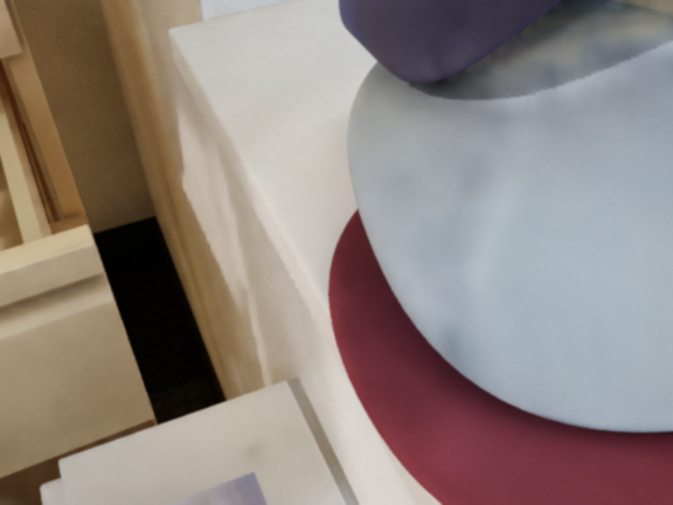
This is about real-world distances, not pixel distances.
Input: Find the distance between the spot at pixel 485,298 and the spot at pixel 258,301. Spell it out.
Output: three hundred nineteen millimetres
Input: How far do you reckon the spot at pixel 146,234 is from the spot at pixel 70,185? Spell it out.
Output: seven hundred eight millimetres
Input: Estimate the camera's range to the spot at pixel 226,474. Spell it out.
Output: four hundred twenty-two millimetres
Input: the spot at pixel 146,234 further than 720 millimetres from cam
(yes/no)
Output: yes
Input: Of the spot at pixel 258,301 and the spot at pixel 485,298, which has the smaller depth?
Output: the spot at pixel 485,298
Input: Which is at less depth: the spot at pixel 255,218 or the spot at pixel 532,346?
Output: the spot at pixel 532,346
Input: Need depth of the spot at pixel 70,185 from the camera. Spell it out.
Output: seven hundred thirty-one millimetres
